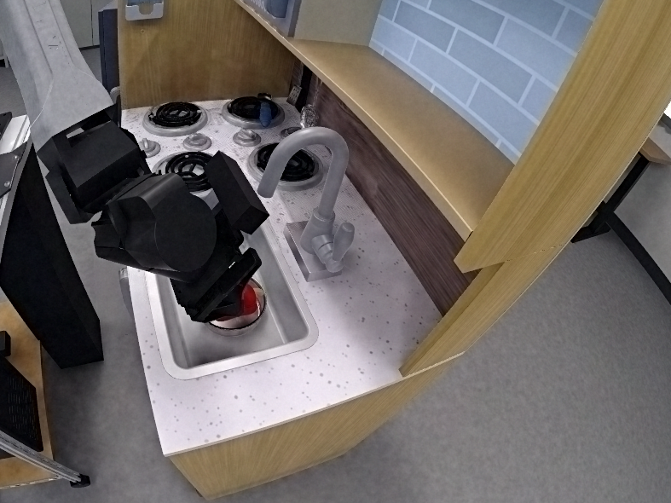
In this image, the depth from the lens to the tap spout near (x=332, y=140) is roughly 37 centimeters.
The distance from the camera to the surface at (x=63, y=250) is 69 centimeters.
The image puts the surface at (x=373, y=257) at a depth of 54 centimeters.
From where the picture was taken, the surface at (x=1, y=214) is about 34 centimeters away.
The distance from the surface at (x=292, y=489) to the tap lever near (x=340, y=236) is 73 centimeters.
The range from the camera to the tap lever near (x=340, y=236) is 42 centimeters.
